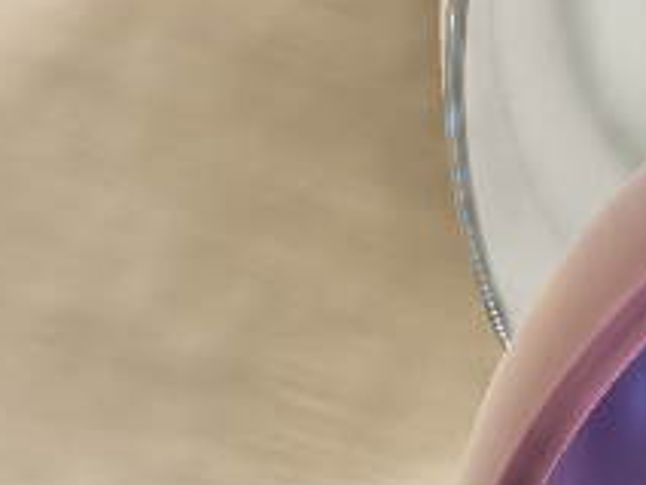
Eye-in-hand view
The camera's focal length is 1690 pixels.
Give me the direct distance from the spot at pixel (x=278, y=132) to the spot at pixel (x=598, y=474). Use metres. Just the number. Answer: 0.116
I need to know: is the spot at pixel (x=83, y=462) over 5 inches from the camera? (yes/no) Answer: Yes.
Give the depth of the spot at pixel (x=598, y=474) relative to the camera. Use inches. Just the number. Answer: 6.4
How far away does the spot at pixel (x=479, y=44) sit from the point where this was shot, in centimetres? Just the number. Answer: 21.7
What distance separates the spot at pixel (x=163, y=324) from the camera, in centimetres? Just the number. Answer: 27.8
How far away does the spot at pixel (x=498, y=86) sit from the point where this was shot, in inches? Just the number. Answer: 9.0
